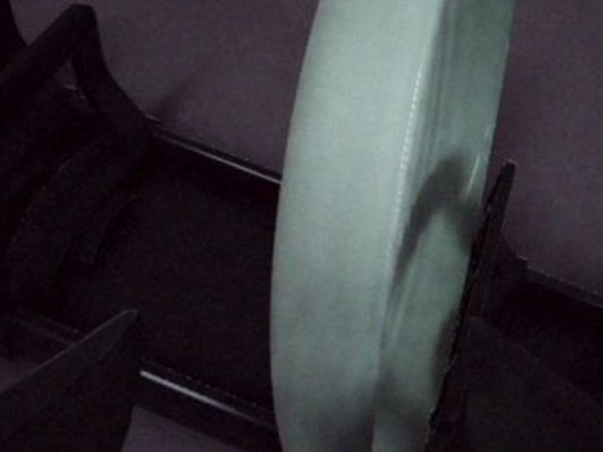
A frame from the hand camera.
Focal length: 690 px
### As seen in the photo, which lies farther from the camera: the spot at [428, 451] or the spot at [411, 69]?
It would be the spot at [428, 451].

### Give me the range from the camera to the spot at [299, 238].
It's 108 millimeters away.

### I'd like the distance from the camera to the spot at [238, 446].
The spot at [238, 446] sits about 243 millimeters away.

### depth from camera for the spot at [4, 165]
I'd say 284 millimeters.

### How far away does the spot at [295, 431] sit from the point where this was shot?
Maybe 121 millimeters.

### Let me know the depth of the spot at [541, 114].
Approximately 367 millimeters.

